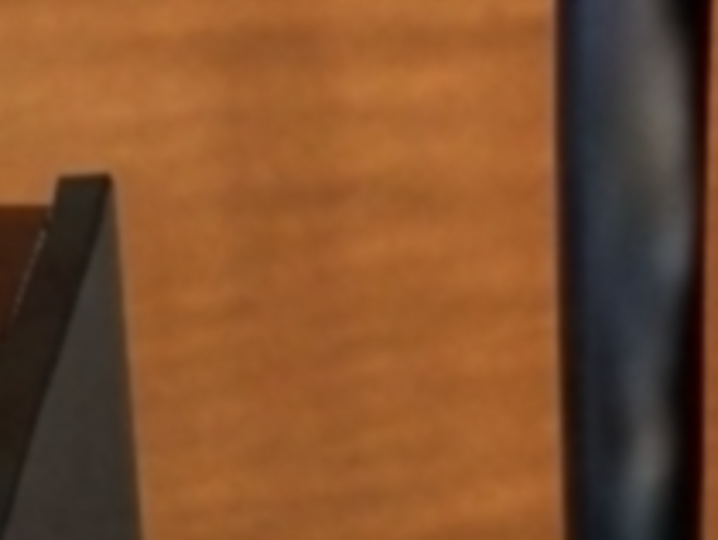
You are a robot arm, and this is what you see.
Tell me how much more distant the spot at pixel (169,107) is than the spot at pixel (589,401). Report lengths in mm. The spot at pixel (169,107) is farther by 38 millimetres.
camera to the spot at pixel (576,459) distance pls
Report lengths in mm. 98 millimetres or so.
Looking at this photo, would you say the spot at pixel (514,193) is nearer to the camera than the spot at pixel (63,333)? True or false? False.
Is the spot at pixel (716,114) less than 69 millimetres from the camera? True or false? False.
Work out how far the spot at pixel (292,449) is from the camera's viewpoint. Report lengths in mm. It's about 146 millimetres away.
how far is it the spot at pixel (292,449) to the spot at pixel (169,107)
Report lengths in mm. 28 millimetres or so.
